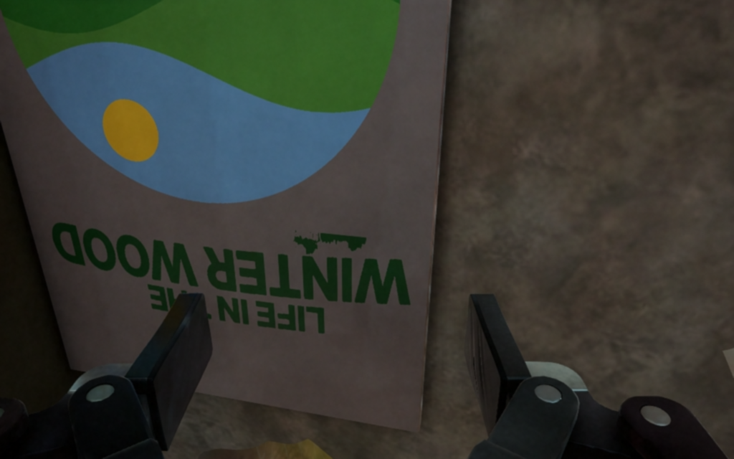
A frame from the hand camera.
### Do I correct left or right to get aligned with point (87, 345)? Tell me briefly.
Left for point (87, 345).

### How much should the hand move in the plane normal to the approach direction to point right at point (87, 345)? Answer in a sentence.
It's 4.2 inches left and 1.9 inches down in the gripper's frame.

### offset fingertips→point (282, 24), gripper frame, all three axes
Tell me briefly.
0.6 inches left, 3.1 inches up and 0.8 inches forward.

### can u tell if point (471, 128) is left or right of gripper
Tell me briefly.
right

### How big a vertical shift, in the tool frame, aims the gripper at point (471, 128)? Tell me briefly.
Around 2.0 inches up, I think.

